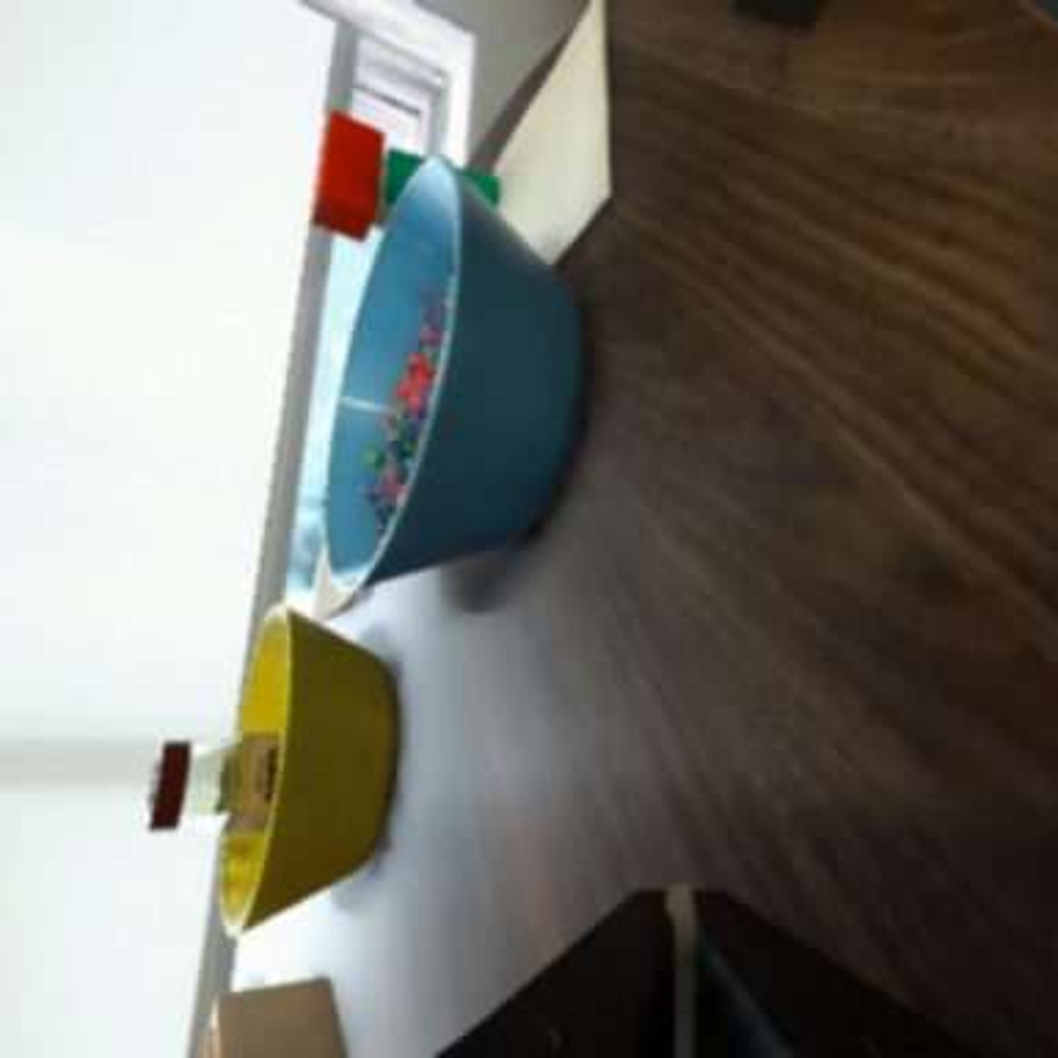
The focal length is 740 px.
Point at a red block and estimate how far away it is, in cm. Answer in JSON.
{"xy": [340, 196], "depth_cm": 40.1}
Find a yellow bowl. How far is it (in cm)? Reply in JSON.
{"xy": [351, 695], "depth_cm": 39.0}
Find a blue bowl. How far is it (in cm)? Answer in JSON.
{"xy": [516, 428], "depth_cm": 25.8}
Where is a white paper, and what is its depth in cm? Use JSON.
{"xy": [566, 185], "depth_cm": 33.5}
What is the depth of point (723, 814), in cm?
18.9
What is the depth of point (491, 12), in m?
1.409
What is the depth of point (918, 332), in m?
0.162
